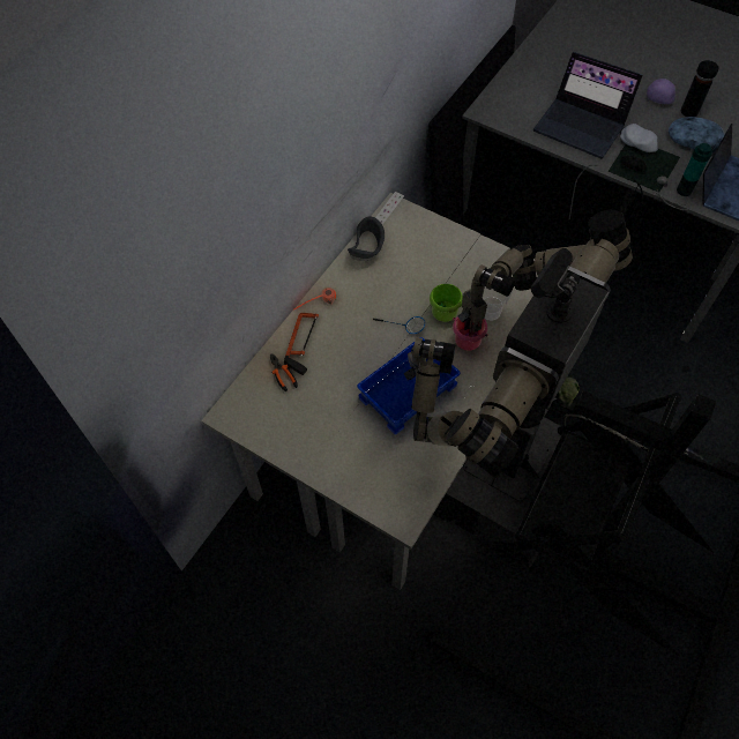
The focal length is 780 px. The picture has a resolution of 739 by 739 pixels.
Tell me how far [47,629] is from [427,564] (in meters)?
1.421

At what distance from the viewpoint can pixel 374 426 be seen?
2596 millimetres

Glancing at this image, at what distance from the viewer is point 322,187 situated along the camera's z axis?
8.583ft

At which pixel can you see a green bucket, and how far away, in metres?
[452, 298], 2.831 metres

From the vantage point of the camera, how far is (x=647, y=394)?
352.2 cm

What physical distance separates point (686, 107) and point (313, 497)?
224.5 centimetres

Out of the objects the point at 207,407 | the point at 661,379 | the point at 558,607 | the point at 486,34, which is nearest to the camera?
the point at 207,407

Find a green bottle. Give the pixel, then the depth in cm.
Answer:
(691, 176), 300.4 cm

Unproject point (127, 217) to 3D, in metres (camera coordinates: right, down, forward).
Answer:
(-0.560, -0.351, 1.811)

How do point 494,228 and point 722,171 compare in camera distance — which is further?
point 494,228

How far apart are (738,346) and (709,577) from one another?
3.765 feet

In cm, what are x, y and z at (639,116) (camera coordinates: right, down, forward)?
(115.1, -108.2, 333.7)

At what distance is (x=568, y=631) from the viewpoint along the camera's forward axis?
2.990 metres

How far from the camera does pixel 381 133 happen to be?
2825 mm

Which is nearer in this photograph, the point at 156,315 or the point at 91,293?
the point at 91,293

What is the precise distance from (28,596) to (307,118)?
1.592m

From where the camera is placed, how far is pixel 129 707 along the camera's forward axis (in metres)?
2.859

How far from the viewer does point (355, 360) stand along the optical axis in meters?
2.729

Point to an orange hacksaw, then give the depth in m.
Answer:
(295,366), 2.691 m

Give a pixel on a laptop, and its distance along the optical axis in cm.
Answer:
(589, 88), 326.7 cm

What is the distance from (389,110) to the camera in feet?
9.163

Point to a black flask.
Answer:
(711, 67)
